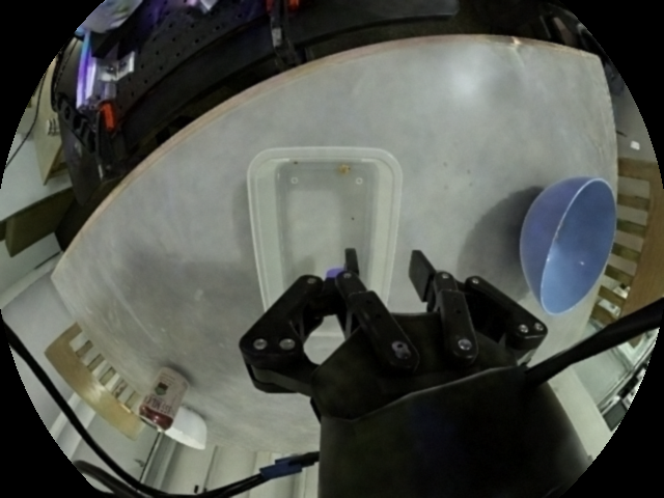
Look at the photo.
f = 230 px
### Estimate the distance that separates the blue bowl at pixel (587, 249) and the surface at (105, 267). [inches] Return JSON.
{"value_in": 26.6}

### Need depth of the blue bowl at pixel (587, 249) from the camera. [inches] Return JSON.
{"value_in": 6.3}

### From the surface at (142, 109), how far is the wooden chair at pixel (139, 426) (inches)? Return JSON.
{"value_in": 36.1}

